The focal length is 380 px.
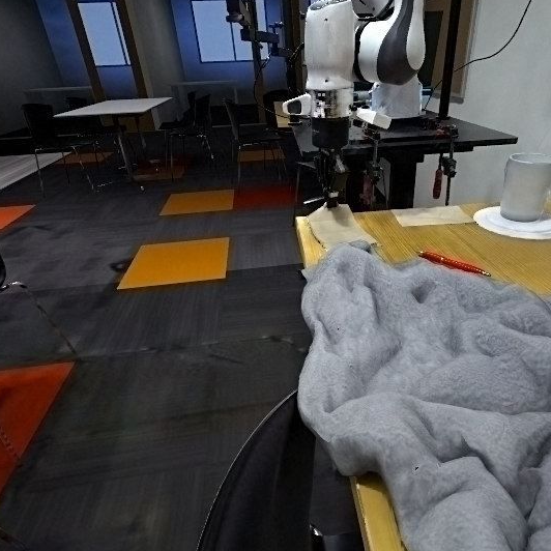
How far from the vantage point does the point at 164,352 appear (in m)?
1.740

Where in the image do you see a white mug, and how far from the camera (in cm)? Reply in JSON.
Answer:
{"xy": [524, 173], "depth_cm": 68.6}

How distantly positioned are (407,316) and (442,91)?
1.128m

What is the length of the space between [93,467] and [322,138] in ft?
4.017

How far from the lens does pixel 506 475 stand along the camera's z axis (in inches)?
10.91

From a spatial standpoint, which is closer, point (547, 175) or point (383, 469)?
point (383, 469)

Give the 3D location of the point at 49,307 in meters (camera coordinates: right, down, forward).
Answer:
(-1.189, 0.175, 2.187)

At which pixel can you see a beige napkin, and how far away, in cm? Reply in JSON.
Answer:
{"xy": [423, 220], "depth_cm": 80.7}

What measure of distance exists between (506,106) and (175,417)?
1767 mm

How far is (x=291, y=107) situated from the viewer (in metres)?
0.724

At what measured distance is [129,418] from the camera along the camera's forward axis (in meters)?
1.428

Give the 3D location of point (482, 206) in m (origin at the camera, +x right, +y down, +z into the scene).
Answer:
(0.494, -0.163, 0.857)

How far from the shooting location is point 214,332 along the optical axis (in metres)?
1.828

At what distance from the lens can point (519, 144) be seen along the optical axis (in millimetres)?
1397

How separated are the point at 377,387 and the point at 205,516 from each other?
0.932 metres

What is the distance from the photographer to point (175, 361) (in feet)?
5.500

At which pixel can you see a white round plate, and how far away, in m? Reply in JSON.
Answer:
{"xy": [486, 219], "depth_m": 0.777}

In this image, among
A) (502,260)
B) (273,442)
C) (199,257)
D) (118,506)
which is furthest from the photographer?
(199,257)

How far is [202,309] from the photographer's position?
2.020 meters

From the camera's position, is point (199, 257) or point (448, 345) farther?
point (199, 257)
